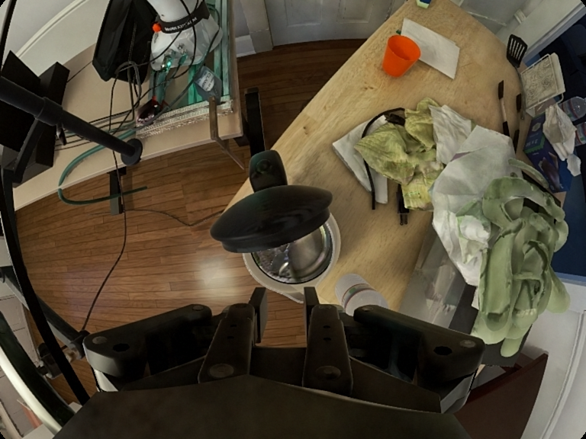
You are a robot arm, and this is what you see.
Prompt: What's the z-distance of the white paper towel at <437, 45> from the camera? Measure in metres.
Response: 0.484

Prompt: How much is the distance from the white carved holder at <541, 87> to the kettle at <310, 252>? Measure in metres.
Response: 0.819

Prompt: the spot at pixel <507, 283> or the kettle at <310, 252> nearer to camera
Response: spot at pixel <507, 283>

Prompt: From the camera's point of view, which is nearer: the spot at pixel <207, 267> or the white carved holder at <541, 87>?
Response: white carved holder at <541, 87>

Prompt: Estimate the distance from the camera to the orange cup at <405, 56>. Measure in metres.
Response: 0.457

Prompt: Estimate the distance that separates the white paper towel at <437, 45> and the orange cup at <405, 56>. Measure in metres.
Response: 0.165

